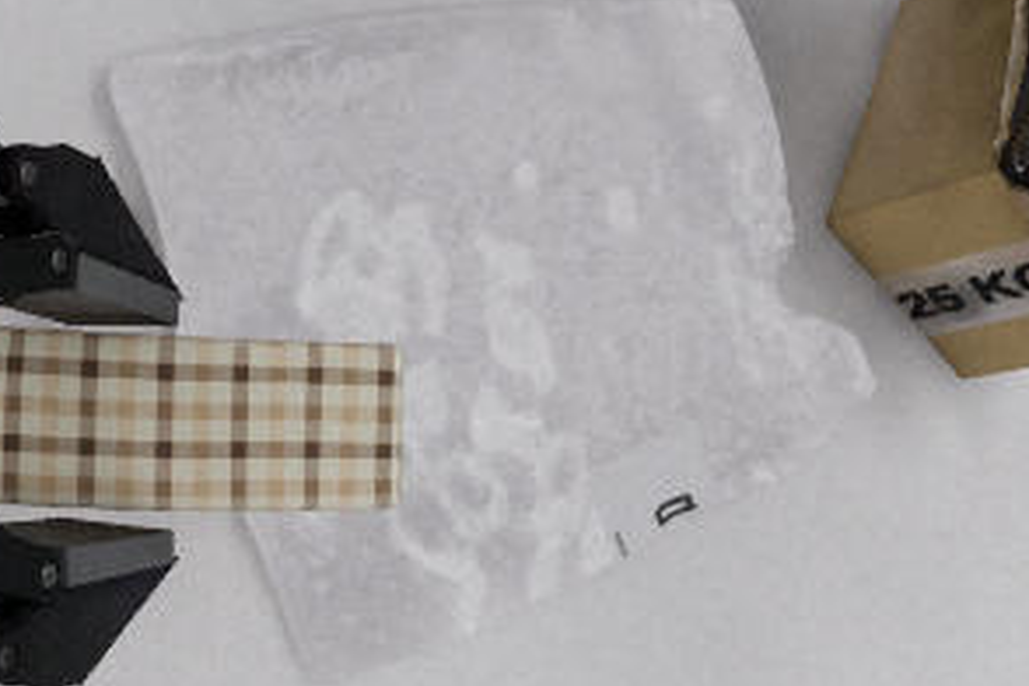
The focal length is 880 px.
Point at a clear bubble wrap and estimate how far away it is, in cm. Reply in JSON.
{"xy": [551, 355], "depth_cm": 30.3}
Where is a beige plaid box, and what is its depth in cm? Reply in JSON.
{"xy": [78, 386], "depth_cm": 13.7}
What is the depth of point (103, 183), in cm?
12.9
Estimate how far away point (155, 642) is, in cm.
22.2
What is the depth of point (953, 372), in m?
0.47
